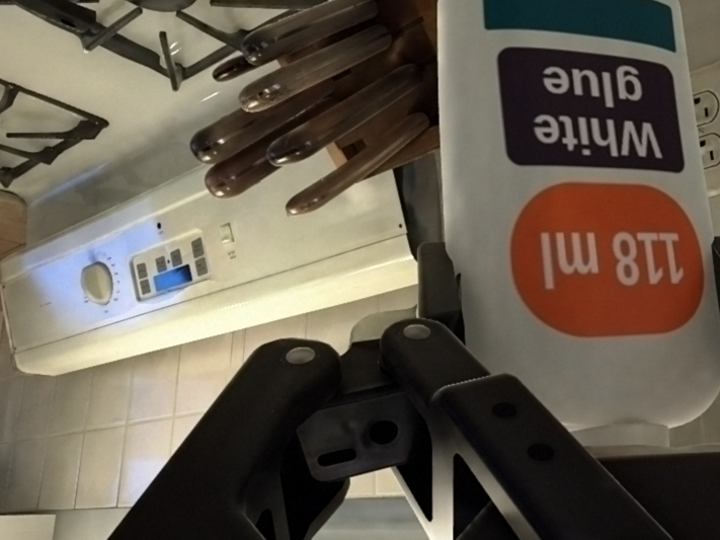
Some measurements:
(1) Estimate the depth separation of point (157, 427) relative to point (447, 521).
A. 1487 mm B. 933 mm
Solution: B.
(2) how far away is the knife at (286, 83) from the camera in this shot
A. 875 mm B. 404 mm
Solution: B.
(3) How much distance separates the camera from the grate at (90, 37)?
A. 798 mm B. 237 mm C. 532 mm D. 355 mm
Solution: A.
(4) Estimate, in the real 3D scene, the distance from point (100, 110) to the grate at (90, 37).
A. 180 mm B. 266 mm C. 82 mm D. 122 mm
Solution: A.
